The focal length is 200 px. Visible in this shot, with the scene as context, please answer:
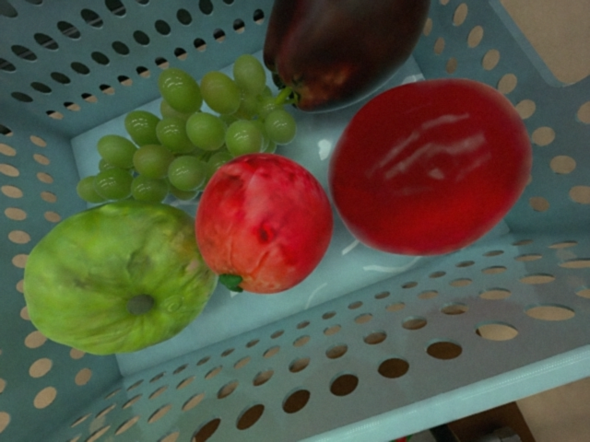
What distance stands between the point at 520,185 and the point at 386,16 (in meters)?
0.08

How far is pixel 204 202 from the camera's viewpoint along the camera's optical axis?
77 mm

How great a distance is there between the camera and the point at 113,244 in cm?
7.4

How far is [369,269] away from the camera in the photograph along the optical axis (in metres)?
0.12

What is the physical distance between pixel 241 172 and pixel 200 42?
0.17 m

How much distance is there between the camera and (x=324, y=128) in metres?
0.14

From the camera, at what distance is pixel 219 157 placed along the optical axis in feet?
0.36

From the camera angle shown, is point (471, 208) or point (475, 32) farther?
point (475, 32)

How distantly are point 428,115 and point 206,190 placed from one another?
82mm

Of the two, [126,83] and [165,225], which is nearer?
[165,225]

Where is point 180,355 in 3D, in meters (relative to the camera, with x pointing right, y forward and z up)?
(-0.076, 0.129, -0.089)

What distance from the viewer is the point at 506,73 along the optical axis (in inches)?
3.60

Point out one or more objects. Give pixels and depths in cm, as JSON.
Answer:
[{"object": "red fake fruit", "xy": [448, 192], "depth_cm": 6.0}, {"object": "green fake grapes", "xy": [187, 142], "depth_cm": 10.3}, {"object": "green round fake fruit", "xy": [159, 286], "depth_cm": 8.3}]

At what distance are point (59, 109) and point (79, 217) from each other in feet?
0.42

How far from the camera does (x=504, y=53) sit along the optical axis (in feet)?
0.29

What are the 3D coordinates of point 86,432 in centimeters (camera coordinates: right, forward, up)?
(-8.9, 8.4, -9.0)

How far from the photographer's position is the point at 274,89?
0.475 ft

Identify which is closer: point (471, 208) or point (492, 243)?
point (471, 208)
